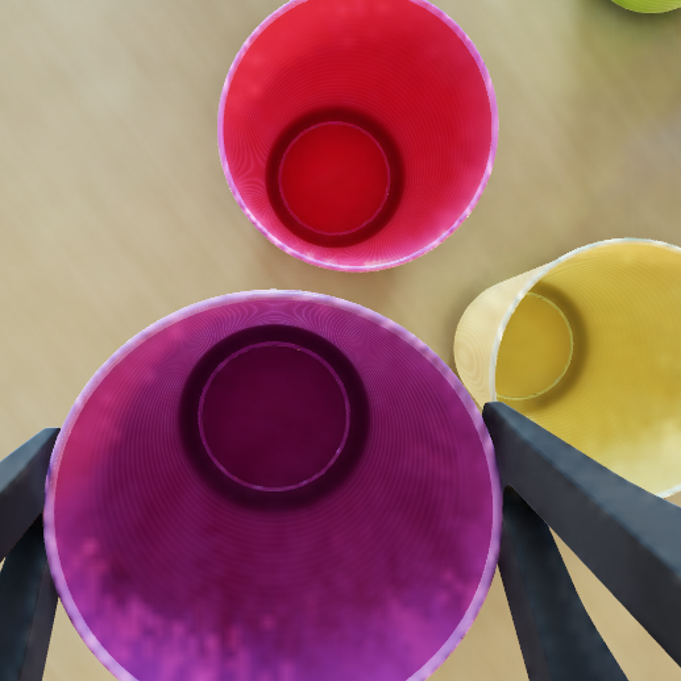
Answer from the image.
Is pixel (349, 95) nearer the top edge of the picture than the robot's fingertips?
Yes.
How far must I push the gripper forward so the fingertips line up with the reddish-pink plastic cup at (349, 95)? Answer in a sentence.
The approach-axis offset between the TCP and the reddish-pink plastic cup at (349, 95) is 160mm.
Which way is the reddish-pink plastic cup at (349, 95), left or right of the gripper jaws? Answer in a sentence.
The side of the gripper that the reddish-pink plastic cup at (349, 95) is on is the right.
